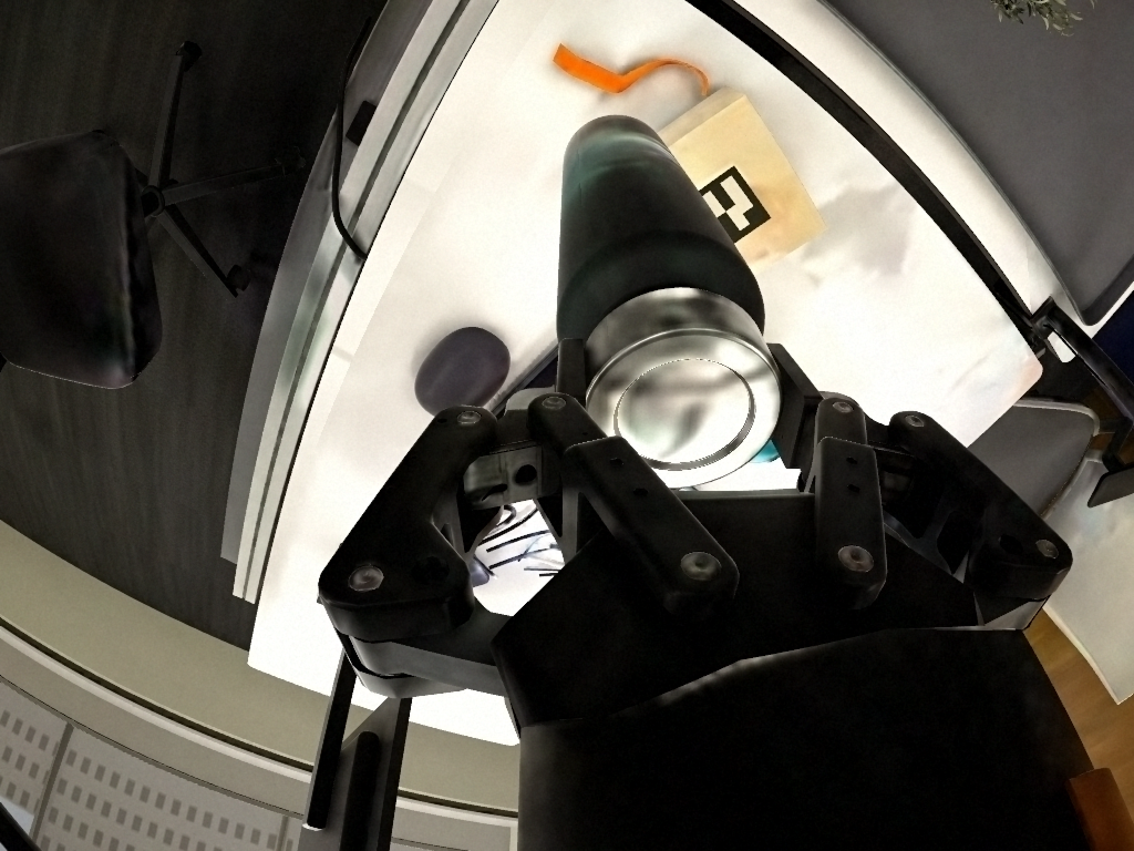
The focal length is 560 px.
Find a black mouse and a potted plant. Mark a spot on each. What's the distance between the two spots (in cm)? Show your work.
Black mouse: pixel (451, 368), depth ≈ 52.9 cm
Potted plant: pixel (1008, 6), depth ≈ 21.9 cm
Offset in the image plane ≈ 47.7 cm
Depth offset = 52.9 - 21.9 = 31.0 cm
Distance = √(offset in the image plane² + depth offset²) = √(47.7² + 31.0²) = 56.9 cm
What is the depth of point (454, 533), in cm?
10.6
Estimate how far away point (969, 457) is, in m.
0.105
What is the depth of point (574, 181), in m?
0.246
